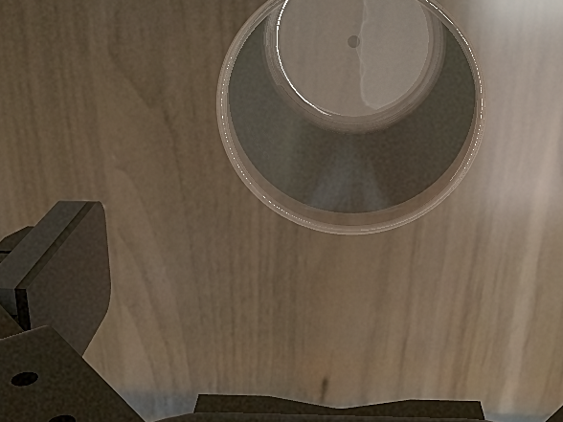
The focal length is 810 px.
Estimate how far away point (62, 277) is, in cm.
12.5
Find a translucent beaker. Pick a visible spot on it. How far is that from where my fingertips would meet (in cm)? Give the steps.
Where the fingertips would meet: pixel (340, 242), depth ~ 15.4 cm
Translucent beaker: pixel (359, 116), depth ~ 31.4 cm
Forward = object depth - fingertip depth = 31.4 - 15.4 = 16.0 cm
Right of the fingertips ~ 0.8 cm
Down from the fingertips ~ -4.0 cm
Straight-line distance = sqrt(forward**2 + right**2 + down**2) = sqrt(16.0**2 + 0.8**2 + (-4.0)**2) = 16.5 cm
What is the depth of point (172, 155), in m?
0.325
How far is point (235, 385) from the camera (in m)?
0.365
